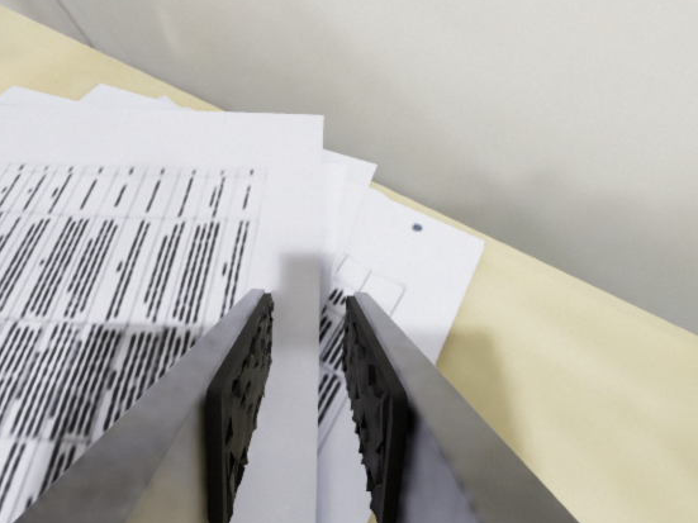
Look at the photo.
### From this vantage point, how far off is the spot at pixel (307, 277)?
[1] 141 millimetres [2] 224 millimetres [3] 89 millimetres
1

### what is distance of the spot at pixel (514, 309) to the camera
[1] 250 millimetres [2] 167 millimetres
2

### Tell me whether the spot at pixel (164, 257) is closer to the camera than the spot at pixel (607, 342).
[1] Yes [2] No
1

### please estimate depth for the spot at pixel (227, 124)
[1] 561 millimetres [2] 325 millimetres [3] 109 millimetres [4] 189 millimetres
4

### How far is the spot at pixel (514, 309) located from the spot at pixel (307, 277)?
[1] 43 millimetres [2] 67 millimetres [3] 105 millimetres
3

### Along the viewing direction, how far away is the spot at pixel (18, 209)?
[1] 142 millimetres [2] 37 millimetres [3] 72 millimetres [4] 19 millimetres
1

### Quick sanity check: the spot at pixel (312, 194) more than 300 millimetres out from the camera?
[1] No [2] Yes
1

